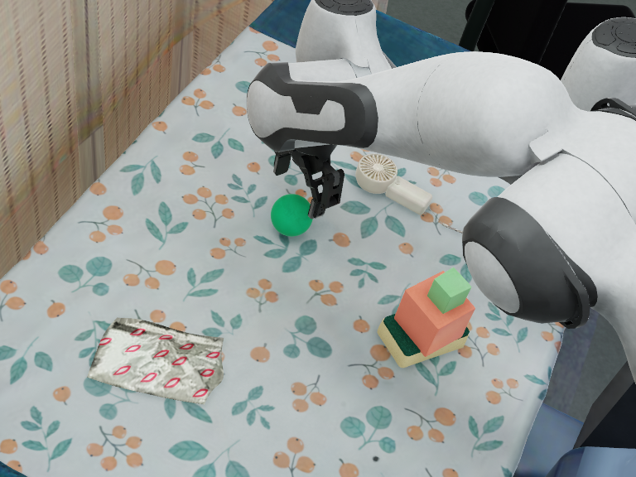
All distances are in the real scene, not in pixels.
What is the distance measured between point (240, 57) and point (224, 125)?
177 mm

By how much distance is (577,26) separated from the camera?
2.30m

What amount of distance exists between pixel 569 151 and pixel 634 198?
0.06 metres

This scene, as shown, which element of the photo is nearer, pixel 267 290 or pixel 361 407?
pixel 361 407

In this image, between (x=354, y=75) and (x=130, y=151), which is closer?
(x=354, y=75)

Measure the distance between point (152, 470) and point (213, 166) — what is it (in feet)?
1.68

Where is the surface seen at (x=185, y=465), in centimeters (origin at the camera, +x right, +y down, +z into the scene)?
(-16.0, 27.4, 109.7)

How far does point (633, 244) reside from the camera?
2.254ft

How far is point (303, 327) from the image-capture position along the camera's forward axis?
1.25 metres

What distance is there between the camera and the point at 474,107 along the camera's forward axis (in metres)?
0.74

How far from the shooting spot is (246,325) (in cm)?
124.0

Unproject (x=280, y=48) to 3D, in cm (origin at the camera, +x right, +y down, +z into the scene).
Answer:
(-6.7, -34.0, 163.2)

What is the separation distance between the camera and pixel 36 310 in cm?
120.1

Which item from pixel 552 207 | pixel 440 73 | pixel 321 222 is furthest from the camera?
pixel 321 222

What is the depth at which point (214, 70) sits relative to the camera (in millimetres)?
1563

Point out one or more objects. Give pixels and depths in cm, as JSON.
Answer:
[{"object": "beige mini fan", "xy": [377, 168], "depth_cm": 142.8}, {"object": "silver foil packet", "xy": [142, 358], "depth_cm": 117.3}, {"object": "small light green cube", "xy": [446, 291], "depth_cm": 116.0}, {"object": "green ball", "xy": [291, 210], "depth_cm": 131.1}, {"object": "orange cube block", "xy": [413, 318], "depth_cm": 120.6}]

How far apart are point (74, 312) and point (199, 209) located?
0.831 ft

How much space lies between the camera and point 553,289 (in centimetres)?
68.0
